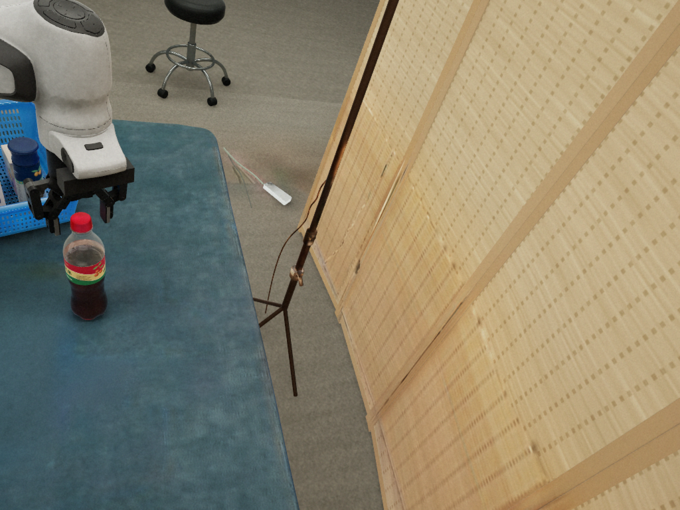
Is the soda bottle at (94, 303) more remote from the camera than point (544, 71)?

no

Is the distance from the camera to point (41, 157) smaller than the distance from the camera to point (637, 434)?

no

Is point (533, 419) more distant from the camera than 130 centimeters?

no

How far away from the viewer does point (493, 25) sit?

119.6 centimeters

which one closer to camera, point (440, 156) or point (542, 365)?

point (542, 365)

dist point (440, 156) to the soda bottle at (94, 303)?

95.4 centimeters

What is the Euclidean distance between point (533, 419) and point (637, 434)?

24.1 centimeters

